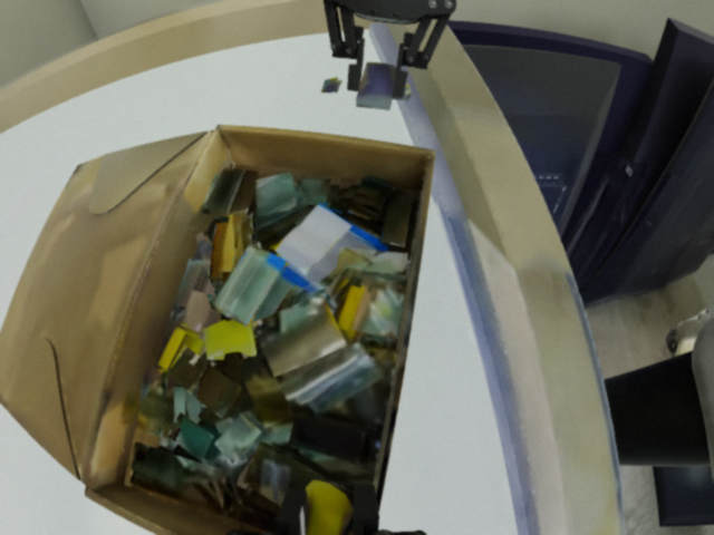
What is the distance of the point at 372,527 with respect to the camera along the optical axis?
95 millimetres

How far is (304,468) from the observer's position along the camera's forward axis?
0.155m

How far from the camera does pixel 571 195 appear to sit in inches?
34.08

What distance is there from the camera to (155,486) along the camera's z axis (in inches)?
5.92

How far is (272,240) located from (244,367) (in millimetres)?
81

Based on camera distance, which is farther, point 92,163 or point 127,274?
point 92,163

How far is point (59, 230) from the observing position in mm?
231

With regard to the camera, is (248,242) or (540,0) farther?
(540,0)

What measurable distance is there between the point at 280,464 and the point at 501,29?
803 mm

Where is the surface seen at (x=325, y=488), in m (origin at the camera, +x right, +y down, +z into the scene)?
(-0.011, 0.078, 0.113)

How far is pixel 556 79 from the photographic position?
24.97 inches

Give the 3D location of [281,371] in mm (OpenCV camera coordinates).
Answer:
(-39, 53, 180)

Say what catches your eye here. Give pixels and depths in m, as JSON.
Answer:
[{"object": "purple rectangular block", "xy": [375, 84], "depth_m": 0.241}, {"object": "yellow plastic chip", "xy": [227, 331], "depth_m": 0.188}, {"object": "brown cardboard box", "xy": [115, 295], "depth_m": 0.176}]

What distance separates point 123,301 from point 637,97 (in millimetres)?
1135

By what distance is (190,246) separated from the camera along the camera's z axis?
0.713ft

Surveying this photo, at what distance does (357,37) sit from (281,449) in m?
0.262

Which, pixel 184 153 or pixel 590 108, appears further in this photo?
pixel 590 108

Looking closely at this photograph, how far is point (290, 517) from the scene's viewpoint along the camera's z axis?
3.83 inches
